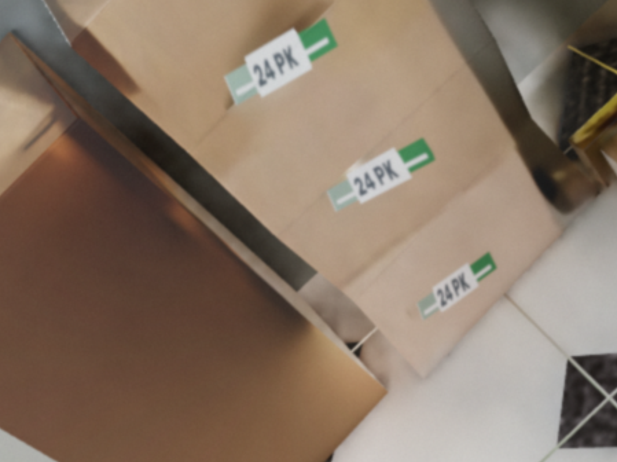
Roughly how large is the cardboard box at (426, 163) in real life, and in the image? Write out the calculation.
Actual size ≈ 33.5 cm
Opposite edges: (313, 267), (515, 83)
Size in pixels = sqrt((515 - 313)^2 + (267 - 83)^2) = 273 px
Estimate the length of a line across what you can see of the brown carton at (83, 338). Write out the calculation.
Actual size ≈ 33.1 cm
Opposite edges: (1, 429), (203, 207)
Size in pixels = sqrt((203 - 1)^2 + (429 - 207)^2) = 300 px
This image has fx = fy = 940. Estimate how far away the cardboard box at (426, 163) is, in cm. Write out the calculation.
Distance from the camera = focal length * actual size / size in pixels = 940 * 33.5 / 273 = 115.3 cm
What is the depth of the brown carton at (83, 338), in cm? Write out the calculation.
Distance from the camera = focal length * actual size / size in pixels = 940 * 33.1 / 300 = 103.7 cm
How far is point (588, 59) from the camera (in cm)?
144.3
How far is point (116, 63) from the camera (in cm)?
90.6
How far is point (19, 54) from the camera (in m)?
1.09
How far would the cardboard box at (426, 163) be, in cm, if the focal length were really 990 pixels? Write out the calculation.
Distance from the camera = focal length * actual size / size in pixels = 990 * 33.5 / 273 = 121.5 cm
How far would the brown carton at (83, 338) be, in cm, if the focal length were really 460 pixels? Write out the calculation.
Distance from the camera = focal length * actual size / size in pixels = 460 * 33.1 / 300 = 50.8 cm
